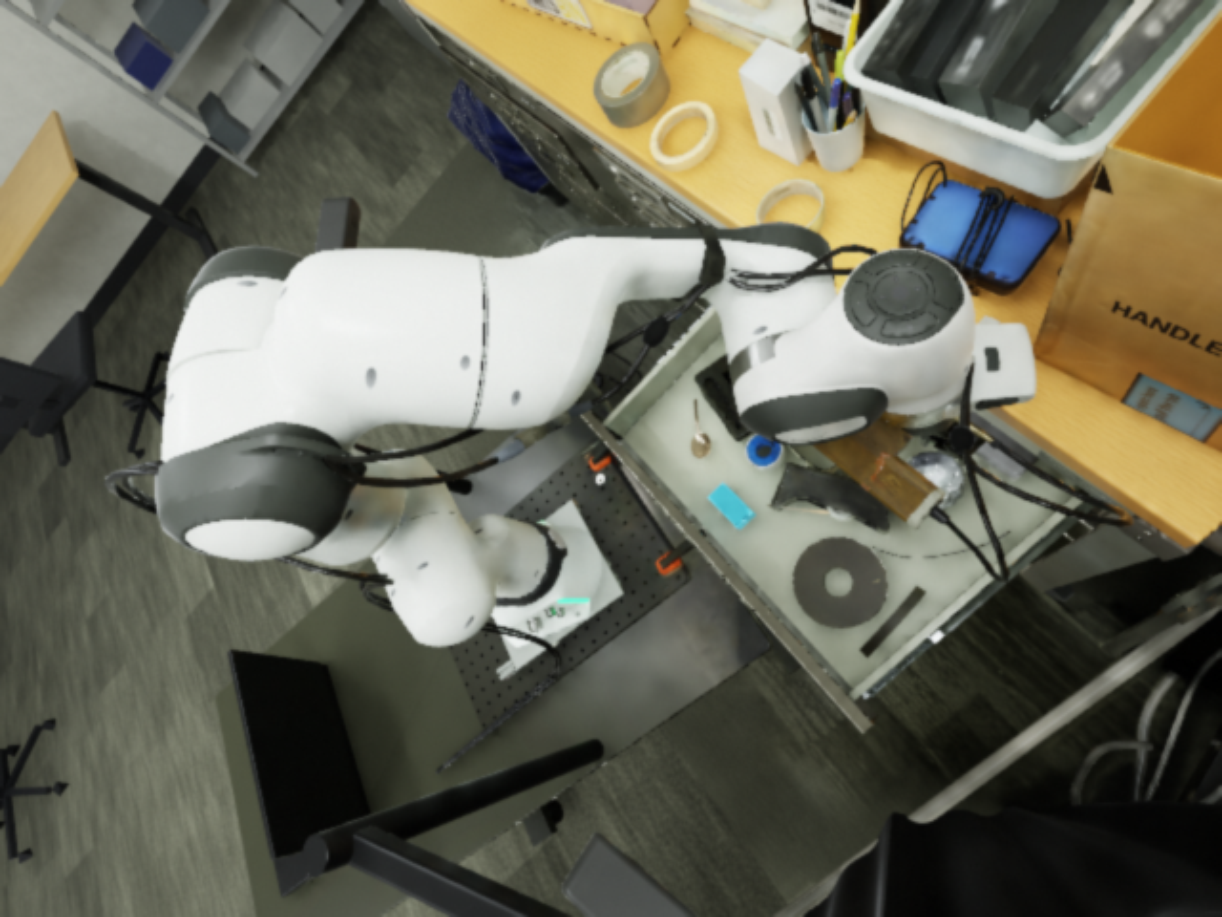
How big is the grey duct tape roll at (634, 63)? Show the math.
True size: about 12.2 cm
Edge pixels: (615, 51), (649, 120)
Apparent size = sqrt((649 - 615)^2 + (120 - 51)^2) = 77 px
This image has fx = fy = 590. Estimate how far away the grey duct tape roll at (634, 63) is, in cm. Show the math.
Distance from the camera = focal length * true size / apparent size = 590 * 12.2 / 77 = 93.5 cm
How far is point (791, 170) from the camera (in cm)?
79.1
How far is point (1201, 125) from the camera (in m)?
0.33
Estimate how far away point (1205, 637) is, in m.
1.18
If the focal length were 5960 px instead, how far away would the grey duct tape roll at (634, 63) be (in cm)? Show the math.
Distance from the camera = focal length * true size / apparent size = 5960 * 12.2 / 77 = 944.3 cm
